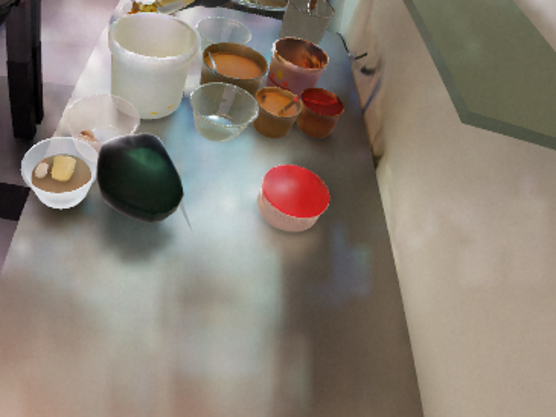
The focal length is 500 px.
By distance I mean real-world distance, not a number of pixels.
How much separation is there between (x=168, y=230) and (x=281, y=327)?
0.294 metres

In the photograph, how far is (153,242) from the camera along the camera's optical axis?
37.69 inches

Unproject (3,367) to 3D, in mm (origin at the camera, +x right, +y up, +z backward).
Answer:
(-449, -258, -712)

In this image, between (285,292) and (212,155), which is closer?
(285,292)

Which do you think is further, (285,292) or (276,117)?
(276,117)

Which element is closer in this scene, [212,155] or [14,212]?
[212,155]

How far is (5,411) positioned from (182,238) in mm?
473

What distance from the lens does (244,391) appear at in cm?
80.8

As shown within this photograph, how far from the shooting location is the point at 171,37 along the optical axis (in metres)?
1.204

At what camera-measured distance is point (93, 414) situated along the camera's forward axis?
28.01 inches

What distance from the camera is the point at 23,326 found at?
0.769 meters

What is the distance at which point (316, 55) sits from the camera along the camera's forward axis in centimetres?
137.3

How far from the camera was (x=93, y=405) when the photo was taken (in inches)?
28.40

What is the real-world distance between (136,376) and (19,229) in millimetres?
373

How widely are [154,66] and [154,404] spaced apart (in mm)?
690

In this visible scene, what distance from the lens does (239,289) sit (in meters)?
0.941

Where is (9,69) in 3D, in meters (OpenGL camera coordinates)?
(-0.921, 0.470, -1.516)
